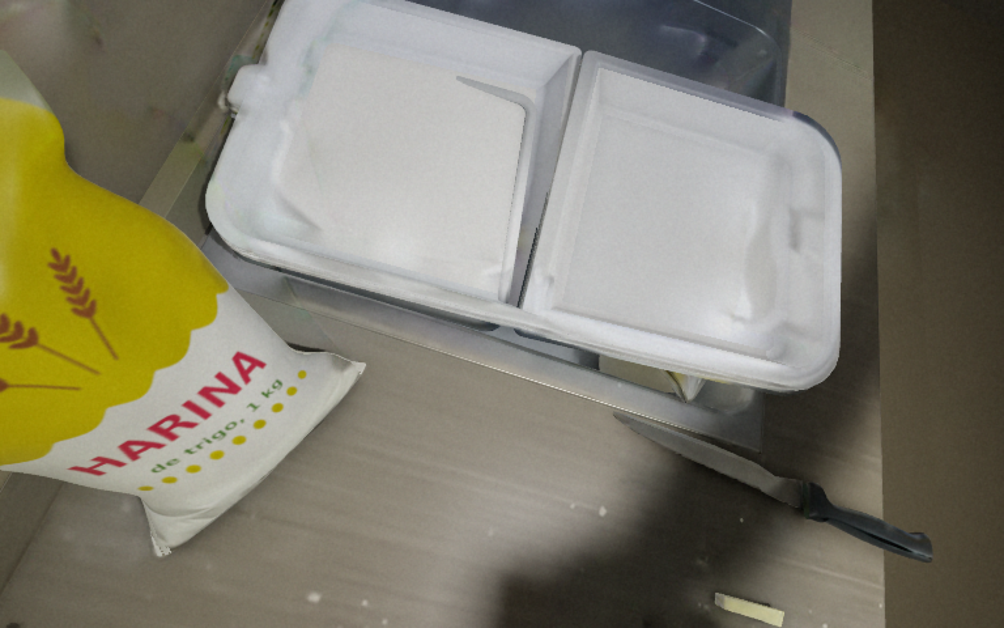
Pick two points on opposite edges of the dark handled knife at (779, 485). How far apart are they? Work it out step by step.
Physical span ≈ 26.9 cm
Edge pixels: (628, 414), (933, 558)
Span in pixels = √((933 − 628)² + (558 − 414)²) = 337 px
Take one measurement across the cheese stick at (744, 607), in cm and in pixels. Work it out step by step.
Physical span ≈ 5.0 cm
Edge pixels: (715, 599), (782, 619)
Span in pixels = √((782 − 715)² + (619 − 599)²) = 70 px
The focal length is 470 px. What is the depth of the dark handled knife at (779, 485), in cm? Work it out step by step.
Distance from the camera = focal length × physical span ÷ span in pixels = 470 × 26.9 ÷ 337 = 37.5 cm
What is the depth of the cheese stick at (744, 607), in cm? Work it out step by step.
Distance from the camera = focal length × physical span ÷ span in pixels = 470 × 5.0 ÷ 70 = 33.6 cm
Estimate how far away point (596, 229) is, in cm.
39.1
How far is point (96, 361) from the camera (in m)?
0.178
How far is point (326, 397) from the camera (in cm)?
30.0
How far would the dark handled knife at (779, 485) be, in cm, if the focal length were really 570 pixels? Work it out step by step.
Distance from the camera = focal length × physical span ÷ span in pixels = 570 × 26.9 ÷ 337 = 45.5 cm
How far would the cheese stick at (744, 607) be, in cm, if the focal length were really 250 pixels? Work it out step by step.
Distance from the camera = focal length × physical span ÷ span in pixels = 250 × 5.0 ÷ 70 = 17.9 cm
